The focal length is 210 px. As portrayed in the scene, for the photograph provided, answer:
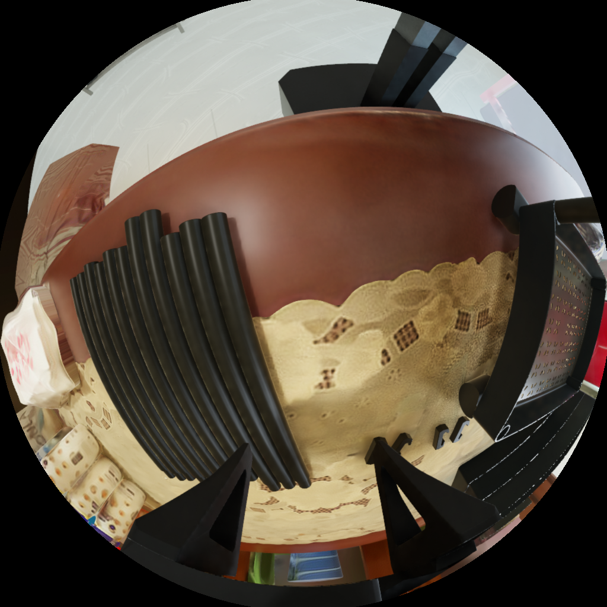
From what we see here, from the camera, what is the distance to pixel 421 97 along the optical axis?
341mm

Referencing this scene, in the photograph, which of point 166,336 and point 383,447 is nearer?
point 383,447

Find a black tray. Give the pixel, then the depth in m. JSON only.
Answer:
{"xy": [529, 317], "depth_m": 0.088}

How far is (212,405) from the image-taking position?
0.442 ft

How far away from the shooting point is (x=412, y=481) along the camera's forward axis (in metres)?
0.054

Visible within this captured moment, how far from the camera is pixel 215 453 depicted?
0.142m

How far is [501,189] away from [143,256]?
288 mm

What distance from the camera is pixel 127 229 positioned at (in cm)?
10.5

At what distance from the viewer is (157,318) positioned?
0.122 metres

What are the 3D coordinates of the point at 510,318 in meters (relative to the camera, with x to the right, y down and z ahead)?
(0.159, 0.012, 0.108)

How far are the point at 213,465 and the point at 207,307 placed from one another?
156 mm

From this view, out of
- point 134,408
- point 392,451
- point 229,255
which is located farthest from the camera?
point 134,408

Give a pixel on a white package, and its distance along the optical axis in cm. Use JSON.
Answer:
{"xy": [75, 377], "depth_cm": 14.2}

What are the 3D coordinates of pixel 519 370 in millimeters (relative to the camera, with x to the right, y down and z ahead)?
(154, 48, 89)

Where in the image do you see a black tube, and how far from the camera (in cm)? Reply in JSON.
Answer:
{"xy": [220, 262], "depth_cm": 11.2}

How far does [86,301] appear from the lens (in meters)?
0.116

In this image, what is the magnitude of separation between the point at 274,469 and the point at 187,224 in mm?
201

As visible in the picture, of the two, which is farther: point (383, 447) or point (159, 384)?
point (159, 384)

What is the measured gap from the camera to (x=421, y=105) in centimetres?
46.3

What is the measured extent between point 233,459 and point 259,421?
62 mm
